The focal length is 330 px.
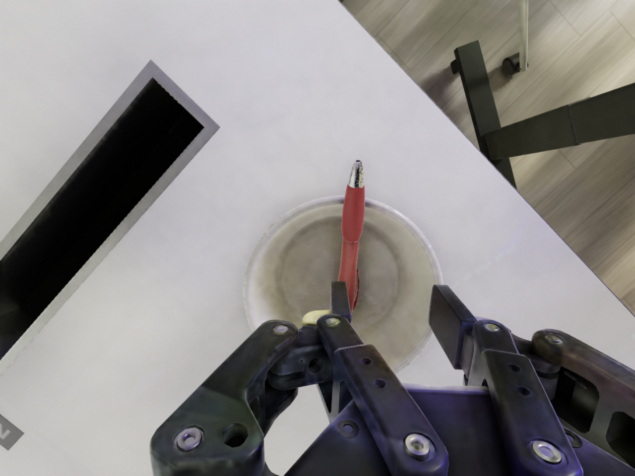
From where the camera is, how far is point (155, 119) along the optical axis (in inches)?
11.93

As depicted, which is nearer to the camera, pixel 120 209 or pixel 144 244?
pixel 144 244

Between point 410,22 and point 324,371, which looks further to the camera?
point 410,22

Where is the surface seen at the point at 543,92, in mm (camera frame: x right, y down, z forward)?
(714, -460, 1056)

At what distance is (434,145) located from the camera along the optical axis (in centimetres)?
26.0

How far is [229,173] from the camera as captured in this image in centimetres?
26.6

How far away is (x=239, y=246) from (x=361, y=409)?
21.2 centimetres

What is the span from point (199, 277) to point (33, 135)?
171 mm

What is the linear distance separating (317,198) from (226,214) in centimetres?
7.5

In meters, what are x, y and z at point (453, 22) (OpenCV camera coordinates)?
(0.419, -0.665, 1.029)

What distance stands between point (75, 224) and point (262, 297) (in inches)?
9.12

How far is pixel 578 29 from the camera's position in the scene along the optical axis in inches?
40.38

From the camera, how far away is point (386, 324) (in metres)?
0.26

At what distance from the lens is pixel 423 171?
0.26 m

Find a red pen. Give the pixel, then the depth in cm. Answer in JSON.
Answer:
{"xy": [353, 208], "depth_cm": 19.4}

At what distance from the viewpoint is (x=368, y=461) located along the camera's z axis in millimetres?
71

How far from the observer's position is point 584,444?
0.251ft
